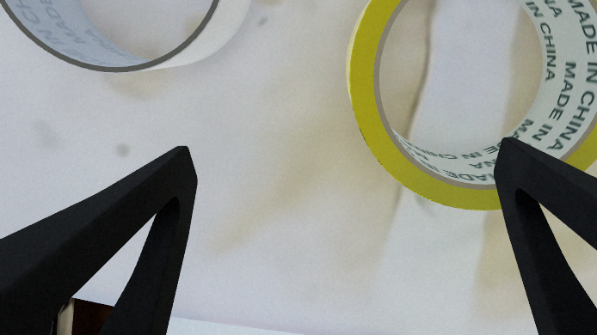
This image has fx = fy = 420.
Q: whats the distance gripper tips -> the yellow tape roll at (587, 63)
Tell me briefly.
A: Close to 9.8 cm.
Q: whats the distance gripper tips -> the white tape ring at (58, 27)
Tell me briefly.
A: Close to 12.1 cm.
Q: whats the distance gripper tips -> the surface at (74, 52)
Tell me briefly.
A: Close to 10.5 cm.
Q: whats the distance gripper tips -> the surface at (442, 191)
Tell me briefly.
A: Close to 4.6 cm.
